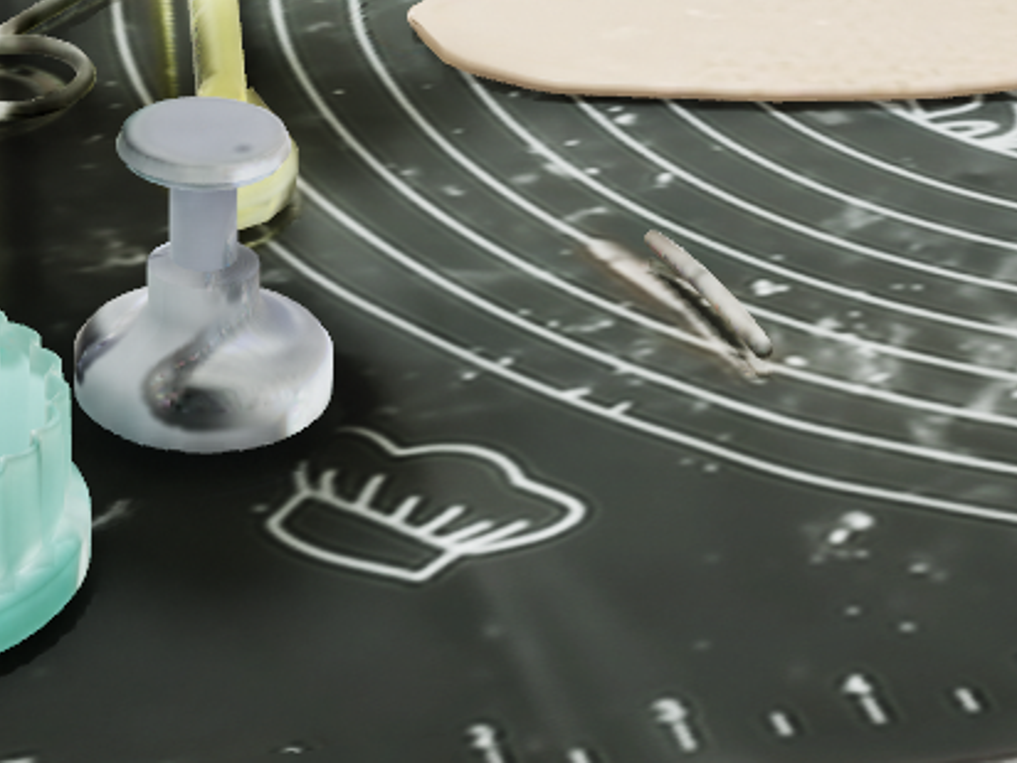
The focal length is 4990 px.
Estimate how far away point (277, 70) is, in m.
0.787
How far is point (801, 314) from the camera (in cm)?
72.0
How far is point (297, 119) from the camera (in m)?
0.772
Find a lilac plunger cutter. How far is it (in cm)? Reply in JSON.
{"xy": [211, 351], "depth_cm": 67.2}
